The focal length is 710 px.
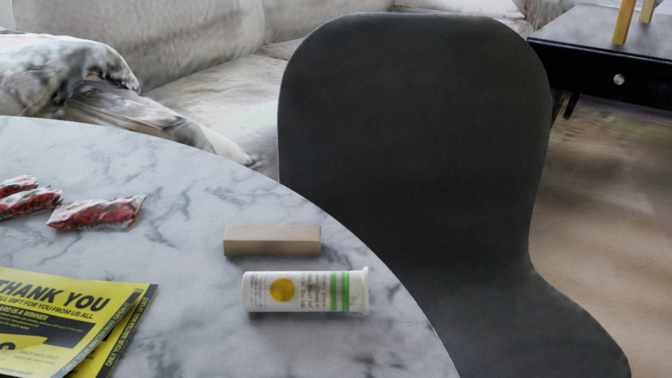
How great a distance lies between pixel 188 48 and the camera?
2.08 m

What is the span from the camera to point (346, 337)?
470 mm

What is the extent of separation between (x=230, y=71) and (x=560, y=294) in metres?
1.40

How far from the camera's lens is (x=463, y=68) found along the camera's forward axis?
3.535ft

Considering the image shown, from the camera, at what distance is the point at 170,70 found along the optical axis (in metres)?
2.04

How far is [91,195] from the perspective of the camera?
646 millimetres

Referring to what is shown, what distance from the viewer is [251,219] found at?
0.61 metres

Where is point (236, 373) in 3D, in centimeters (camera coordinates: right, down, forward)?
(-6.2, 11.5, 43.8)

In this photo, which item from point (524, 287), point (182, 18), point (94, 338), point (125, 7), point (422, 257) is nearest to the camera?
point (94, 338)

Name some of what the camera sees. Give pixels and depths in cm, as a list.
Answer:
- yellow cards [39, 300]: 49.8 cm
- red wrapped candy [81, 210]: 60.3 cm
- wooden block [310, 243]: 55.1 cm
- red wrapped sweet [10, 205]: 60.9 cm

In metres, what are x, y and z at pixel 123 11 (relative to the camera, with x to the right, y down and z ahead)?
(-0.563, -0.469, 1.866)

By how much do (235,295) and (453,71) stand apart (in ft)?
2.21

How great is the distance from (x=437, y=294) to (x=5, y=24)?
147.7cm

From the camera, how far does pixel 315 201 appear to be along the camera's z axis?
1125 mm

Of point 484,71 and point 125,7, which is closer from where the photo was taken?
point 484,71

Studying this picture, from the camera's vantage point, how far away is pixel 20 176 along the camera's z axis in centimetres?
66.0

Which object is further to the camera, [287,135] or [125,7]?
[125,7]

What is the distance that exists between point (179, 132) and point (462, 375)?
2.367 ft
